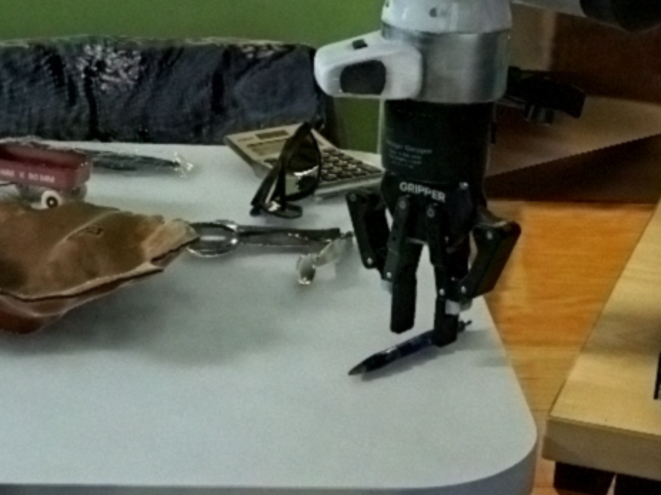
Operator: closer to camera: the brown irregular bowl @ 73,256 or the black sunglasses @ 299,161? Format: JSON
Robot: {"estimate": "brown irregular bowl"}
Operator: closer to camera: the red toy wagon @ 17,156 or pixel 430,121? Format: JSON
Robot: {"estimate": "pixel 430,121"}
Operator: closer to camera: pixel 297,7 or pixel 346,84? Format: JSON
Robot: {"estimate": "pixel 346,84"}
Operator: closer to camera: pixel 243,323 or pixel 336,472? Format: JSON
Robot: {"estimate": "pixel 336,472"}
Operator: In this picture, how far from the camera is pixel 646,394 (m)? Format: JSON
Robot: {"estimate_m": 1.13}
